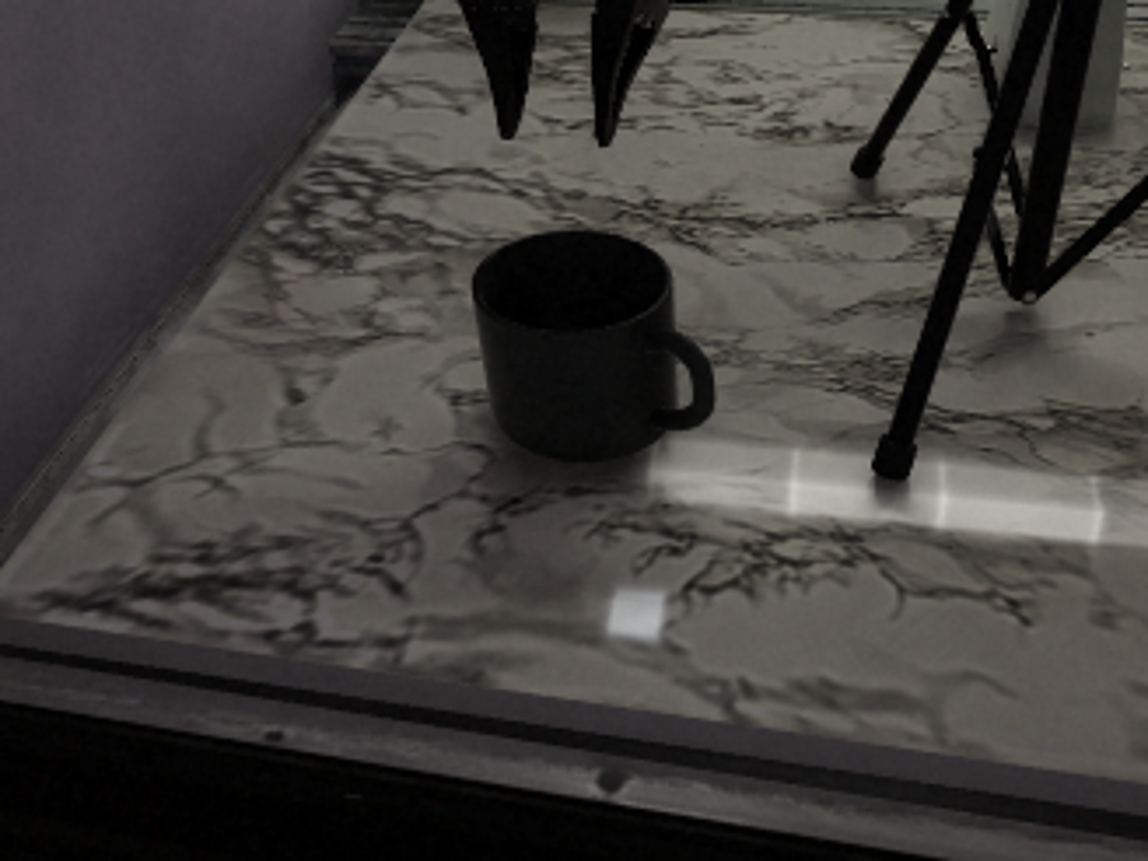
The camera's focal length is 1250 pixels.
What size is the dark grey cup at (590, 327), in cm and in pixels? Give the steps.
Real size ≈ 12.1 cm
Endpoints: (575, 231), (613, 461)
Size in pixels = √((613 − 575)² + (461 − 231)²) = 233 px
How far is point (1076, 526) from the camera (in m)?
0.58
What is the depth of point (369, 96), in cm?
97.0
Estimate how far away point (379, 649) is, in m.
0.54
